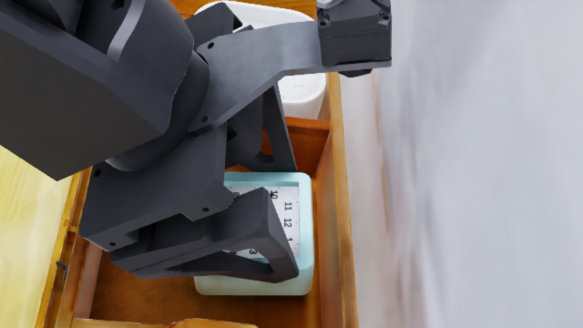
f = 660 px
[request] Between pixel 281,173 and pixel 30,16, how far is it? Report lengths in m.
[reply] 0.183 meters
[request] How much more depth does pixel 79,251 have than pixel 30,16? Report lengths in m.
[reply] 0.107 meters
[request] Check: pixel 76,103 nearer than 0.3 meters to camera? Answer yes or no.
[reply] yes
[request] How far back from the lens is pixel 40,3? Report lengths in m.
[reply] 0.192 meters
